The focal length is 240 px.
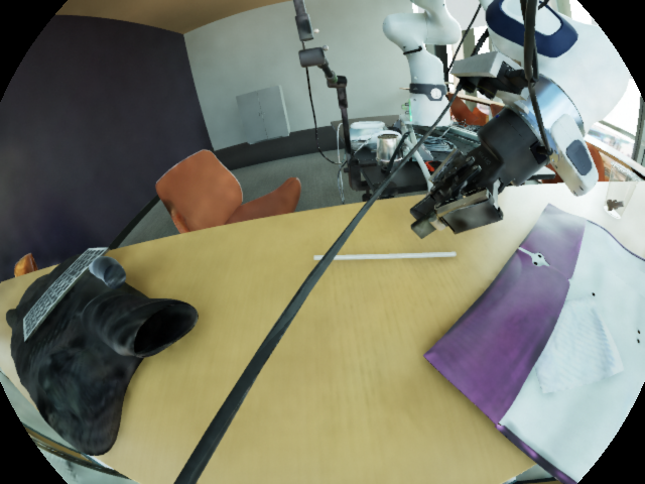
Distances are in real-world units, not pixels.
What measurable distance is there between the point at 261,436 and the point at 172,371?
135 mm

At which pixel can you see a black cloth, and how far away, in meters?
(90, 322), 0.218 meters

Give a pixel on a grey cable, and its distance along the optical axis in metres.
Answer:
[440,142], 0.642 metres

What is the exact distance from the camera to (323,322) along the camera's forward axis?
10.09 inches

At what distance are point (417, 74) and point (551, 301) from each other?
705 mm

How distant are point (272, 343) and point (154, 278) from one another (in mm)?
412

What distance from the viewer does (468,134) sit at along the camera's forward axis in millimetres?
622

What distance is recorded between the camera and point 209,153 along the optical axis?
122.2 centimetres

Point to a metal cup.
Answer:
(383, 155)

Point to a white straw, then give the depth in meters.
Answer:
(419, 256), 0.306 meters

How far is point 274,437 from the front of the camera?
0.524ft

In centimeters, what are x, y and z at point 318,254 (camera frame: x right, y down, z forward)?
(-0.5, 1.8, 34.9)

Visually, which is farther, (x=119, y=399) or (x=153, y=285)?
(x=153, y=285)

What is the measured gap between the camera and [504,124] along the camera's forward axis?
165 mm

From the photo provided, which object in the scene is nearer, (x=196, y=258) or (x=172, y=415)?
(x=172, y=415)

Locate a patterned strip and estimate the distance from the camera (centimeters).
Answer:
(94,253), 40.0 centimeters

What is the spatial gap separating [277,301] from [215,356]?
10.2 centimetres

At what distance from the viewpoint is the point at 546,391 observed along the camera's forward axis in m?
0.124

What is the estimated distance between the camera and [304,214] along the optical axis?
1.471 feet

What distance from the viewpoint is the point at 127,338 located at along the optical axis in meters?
0.174

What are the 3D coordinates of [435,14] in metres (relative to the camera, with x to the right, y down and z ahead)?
(0.313, -0.628, 0.403)

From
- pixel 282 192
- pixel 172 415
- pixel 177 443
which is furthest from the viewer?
pixel 282 192
